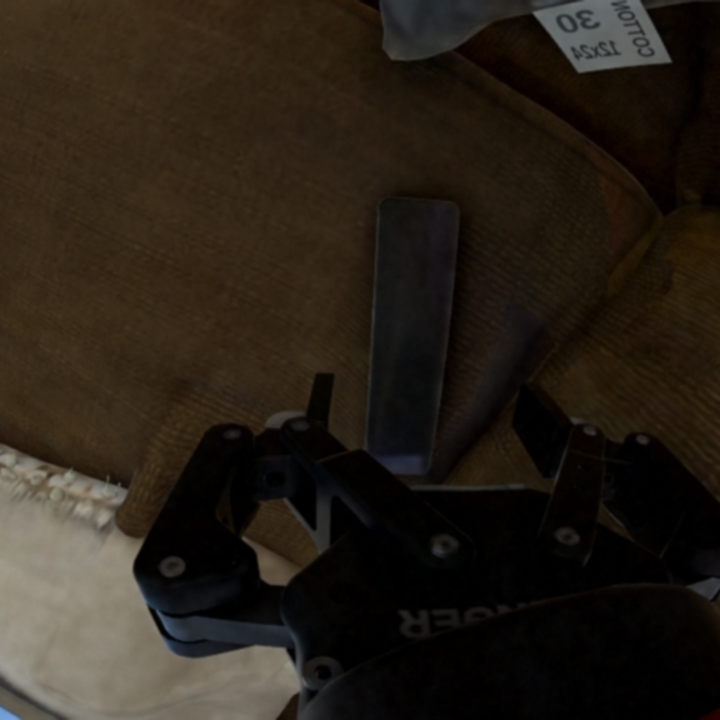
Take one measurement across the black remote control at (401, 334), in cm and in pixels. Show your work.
Real span ≈ 3.7 cm
Edge pixels: (371, 333), (447, 338)
Span in pixels = √((447 - 371)² + (338 - 333)²) = 76 px
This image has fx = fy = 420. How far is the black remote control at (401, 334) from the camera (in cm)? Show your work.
Distance from the camera = focal length × real span / span in pixels = 420 × 3.7 / 76 = 20.4 cm
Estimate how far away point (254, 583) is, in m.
0.070
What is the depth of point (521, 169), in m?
0.189
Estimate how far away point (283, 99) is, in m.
0.175
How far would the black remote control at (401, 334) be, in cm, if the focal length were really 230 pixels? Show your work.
Distance from the camera = focal length × real span / span in pixels = 230 × 3.7 / 76 = 11.2 cm
